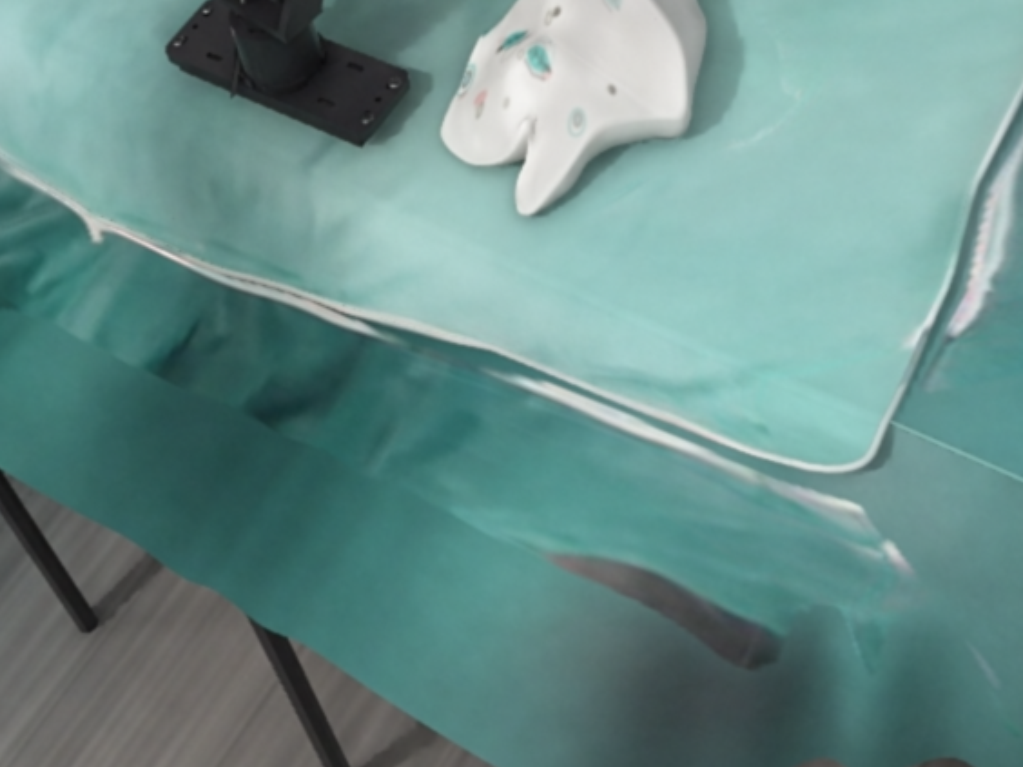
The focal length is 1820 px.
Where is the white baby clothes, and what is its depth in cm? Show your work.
Location: (575, 24)
Endpoints: (505, 16), (675, 137)
Apparent span = √((675 − 505)² + (137 − 16)²) = 209 px
Physical span ≈ 15.6 cm
Distance = focal length × physical span ÷ apparent span = 1820 × 15.6 ÷ 209 = 135.8 cm
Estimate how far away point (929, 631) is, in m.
1.226
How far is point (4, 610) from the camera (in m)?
1.961
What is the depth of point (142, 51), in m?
1.493
